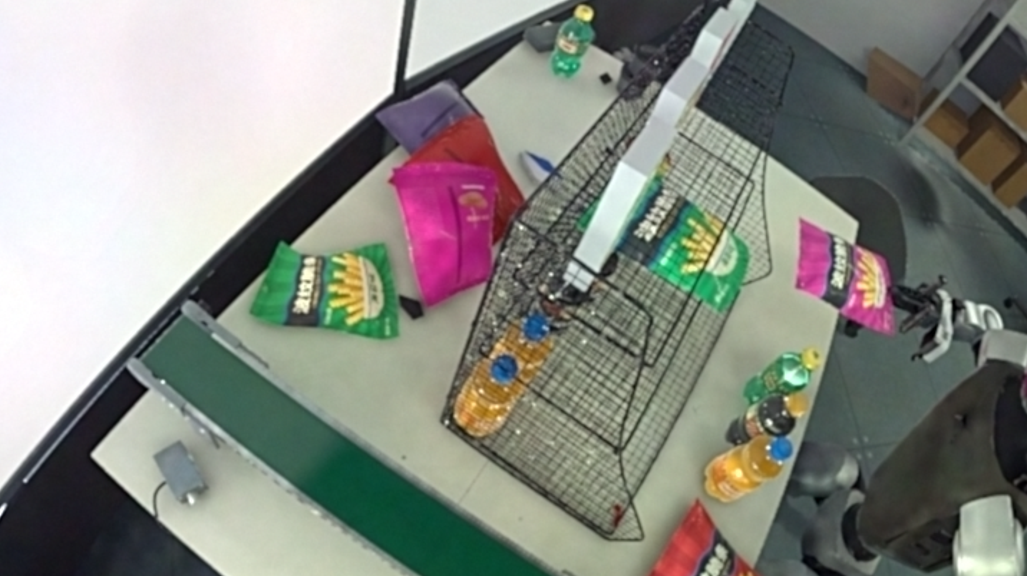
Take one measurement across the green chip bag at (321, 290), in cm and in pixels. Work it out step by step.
Real size ≈ 19.1 cm
Opposite edges: (256, 290), (395, 290)
Apparent size = 395 - 256 = 139 px
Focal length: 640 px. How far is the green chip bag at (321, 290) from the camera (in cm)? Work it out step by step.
Distance from the camera = focal length * real size / apparent size = 640 * 19.1 / 139 = 87.9 cm
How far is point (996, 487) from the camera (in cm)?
47.3
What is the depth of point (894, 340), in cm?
201.6
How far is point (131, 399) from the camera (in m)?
1.184
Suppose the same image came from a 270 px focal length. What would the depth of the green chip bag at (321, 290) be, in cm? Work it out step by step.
Distance from the camera = focal length * real size / apparent size = 270 * 19.1 / 139 = 37.1 cm
